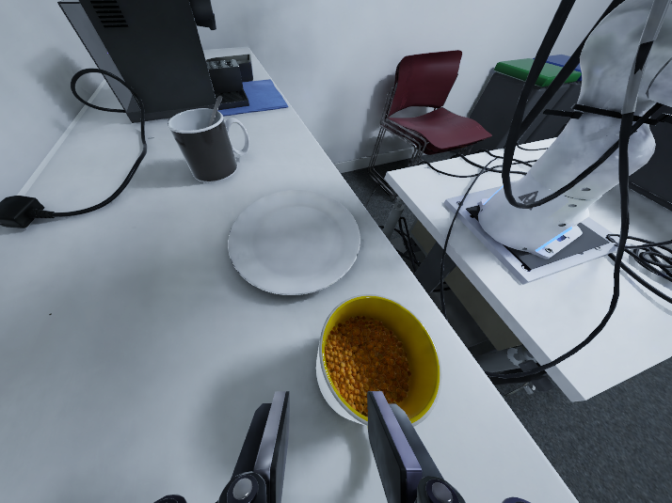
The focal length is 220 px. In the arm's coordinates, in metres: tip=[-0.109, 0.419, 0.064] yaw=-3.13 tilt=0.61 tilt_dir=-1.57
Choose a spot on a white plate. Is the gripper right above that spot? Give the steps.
White plate: at (286, 232)
Spot straight below the gripper: (318, 408)
Gap right in the image: about -0.045 m
Gap up in the image: about 0.211 m
Image right, in the arm's axes = (cos(yaw), sin(yaw)) = (cos(-3.13), sin(-3.13)) = (-1.000, -0.012)
Image up, in the arm's axes = (-sin(yaw), cos(yaw)) = (0.012, -1.000)
Move = gap right * image right + gap up * image up = -0.045 * (-1.000, -0.012) + 0.211 * (0.012, -1.000) = (0.048, -0.210) m
New position = tip + move = (-0.109, 0.419) + (0.048, -0.210) = (-0.061, 0.209) m
Length of the move = sqrt(0.048^2 + (-0.210)^2) = 0.215 m
Lined up (within 0.02 m)? 0.215 >= 0.02, so no
